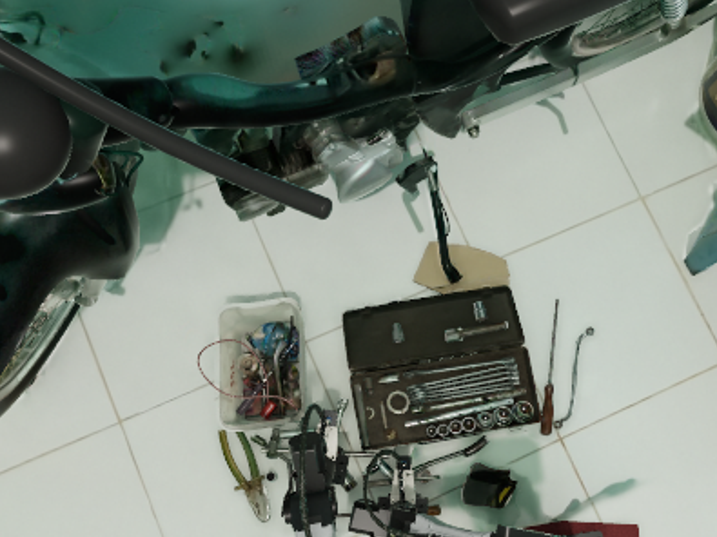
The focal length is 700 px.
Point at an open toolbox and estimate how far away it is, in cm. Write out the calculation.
Location: (373, 336)
Opposite edges: (348, 380), (528, 353)
Size in pixels = sqrt((528 - 348)^2 + (380 - 353)^2) = 182 px
Physical size ≈ 40.8 cm
Distance = focal length * physical size / size in pixels = 700 * 40.8 / 182 = 156.9 cm
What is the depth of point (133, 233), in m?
1.048
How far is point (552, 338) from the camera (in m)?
1.589
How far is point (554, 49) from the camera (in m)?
1.457
